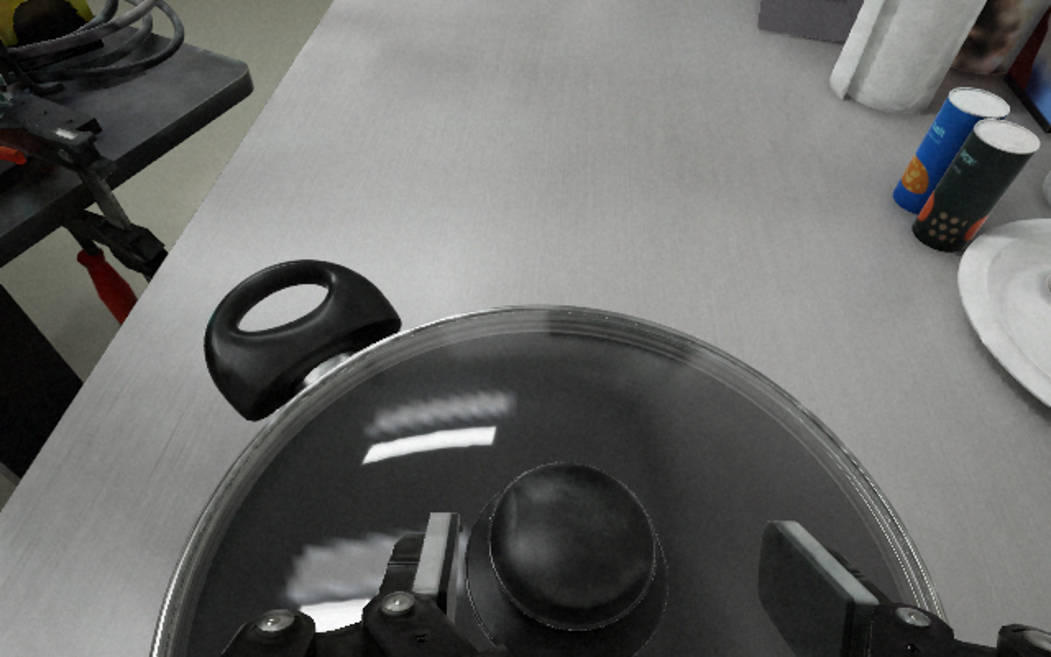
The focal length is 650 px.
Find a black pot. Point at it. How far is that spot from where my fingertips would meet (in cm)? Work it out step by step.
Where the fingertips would meet: at (604, 537), depth ≈ 16.3 cm
Black pot: at (263, 372), depth ≈ 26.5 cm
Forward = object depth - fingertip depth = 26.5 - 16.3 = 10.2 cm
Right of the fingertips ≈ -12.6 cm
Down from the fingertips ≈ -3.5 cm
Distance = √(forward² + right² + down²) = √(10.2² + (-12.6)² + (-3.5)²) = 16.6 cm
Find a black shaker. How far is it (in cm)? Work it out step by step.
Position in the image: (971, 196)
Opposite edges: (948, 167), (998, 202)
Apparent size = √((998 - 948)² + (202 - 167)²) = 61 px
True size ≈ 4.1 cm
Depth = focal length × true size / apparent size = 650 × 4.1 / 61 = 43.7 cm
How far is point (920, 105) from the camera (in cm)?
62.1
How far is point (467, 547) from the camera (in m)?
0.19
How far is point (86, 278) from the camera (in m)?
1.69
